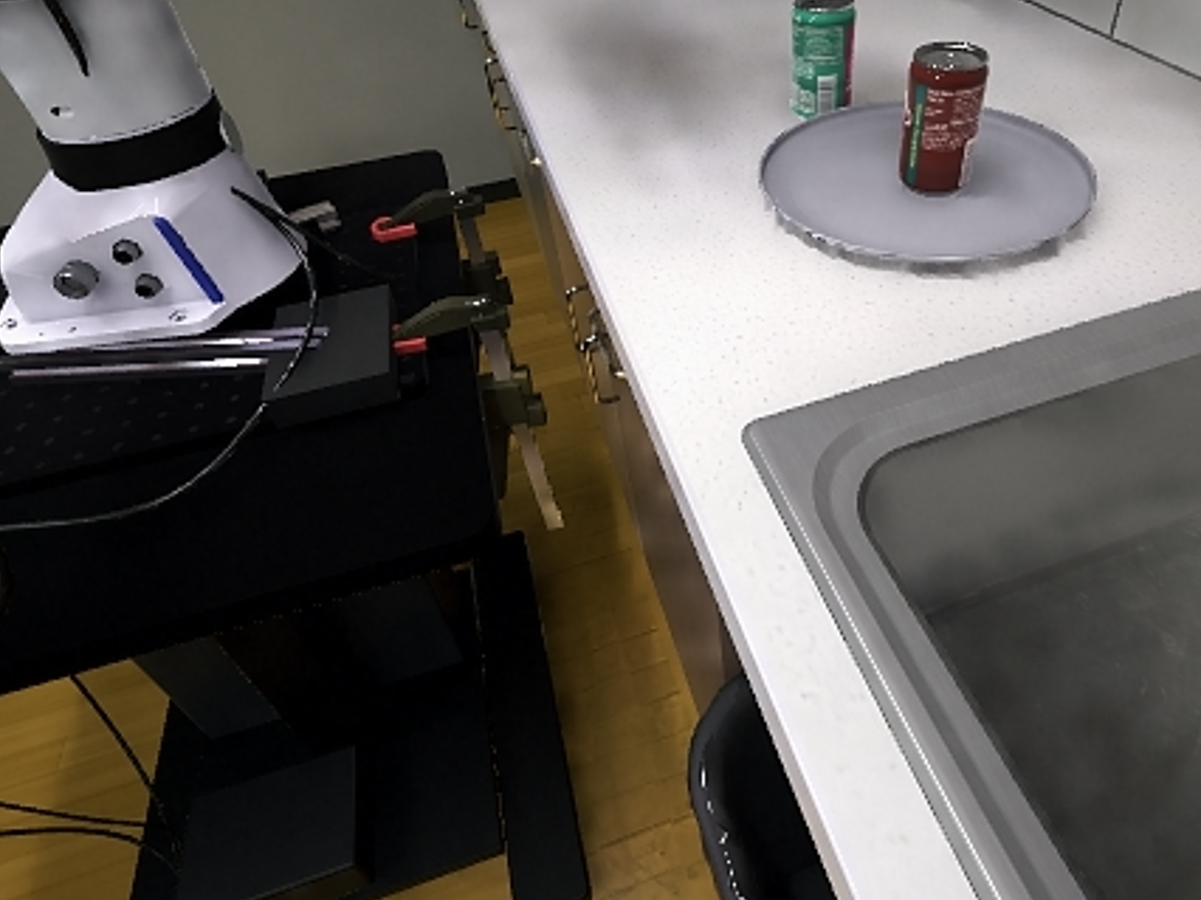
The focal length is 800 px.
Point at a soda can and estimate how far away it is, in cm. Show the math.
Pixel: (937, 83)
Edge pixels: (934, 197), (951, 42)
Size in pixels = sqrt((951 - 934)^2 + (197 - 42)^2) = 156 px
Actual size: about 11.4 cm
Depth = focal length * actual size / size in pixels = 800 * 11.4 / 156 = 58.5 cm
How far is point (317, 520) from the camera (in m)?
0.533
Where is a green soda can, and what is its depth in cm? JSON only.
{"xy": [813, 80], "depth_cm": 72.9}
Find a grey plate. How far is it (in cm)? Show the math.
Pixel: (883, 215)
Edge pixels: (758, 180), (1095, 180)
Size in pixels = 1095 - 758 = 337 px
Actual size: about 26.6 cm
Depth = focal length * actual size / size in pixels = 800 * 26.6 / 337 = 63.1 cm
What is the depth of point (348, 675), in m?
1.023
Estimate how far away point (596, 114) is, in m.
0.809
